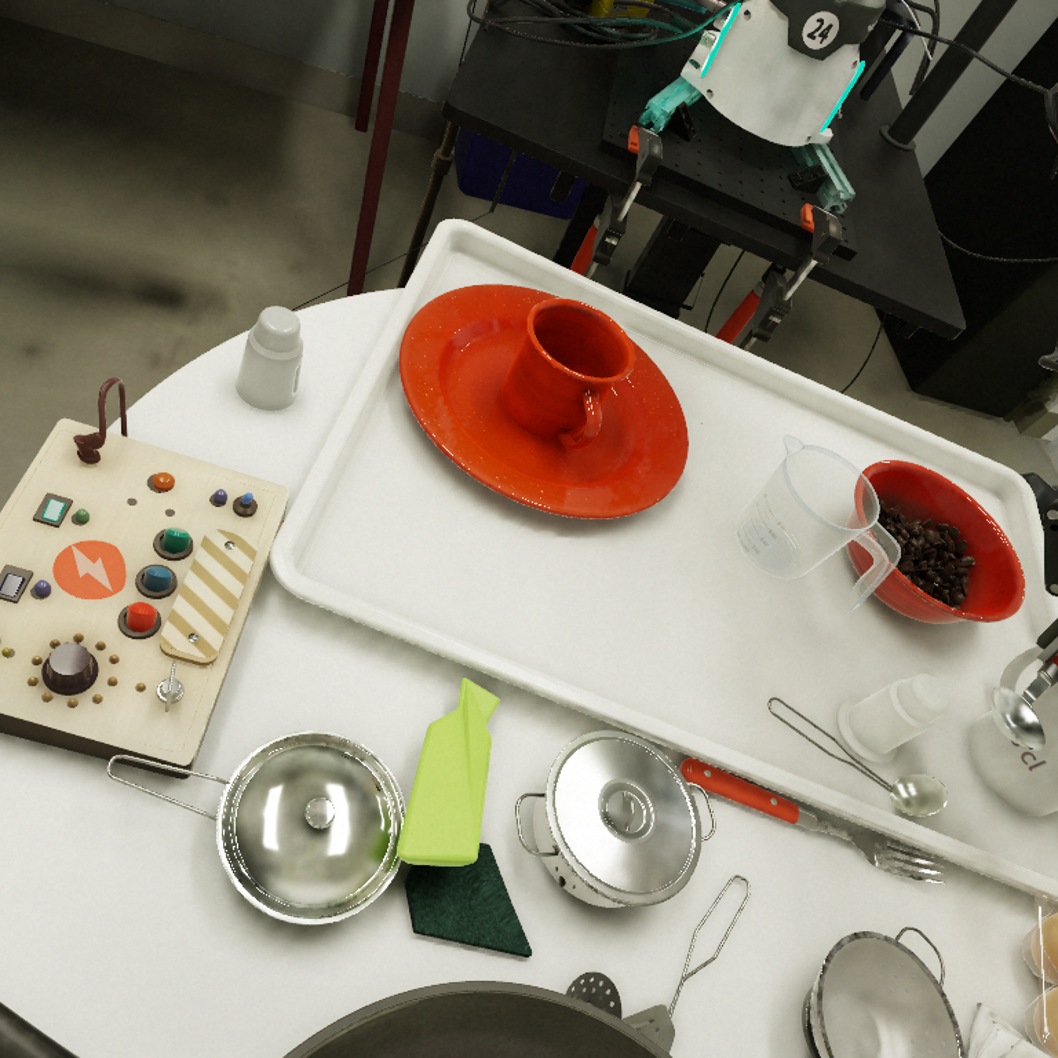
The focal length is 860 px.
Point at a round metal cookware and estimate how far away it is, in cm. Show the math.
Position in the image: (306, 863)
Edges: (312, 732), (312, 918)
Size in the image = 918 - 732 = 186 px
Actual size ≈ 9.5 cm
Depth = focal length · actual size / size in the image = 860 · 9.5 / 186 = 43.9 cm
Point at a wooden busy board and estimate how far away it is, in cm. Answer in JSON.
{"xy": [35, 638], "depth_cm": 45.7}
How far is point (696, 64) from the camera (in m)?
0.956
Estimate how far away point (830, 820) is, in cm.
59.0
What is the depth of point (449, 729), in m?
0.508
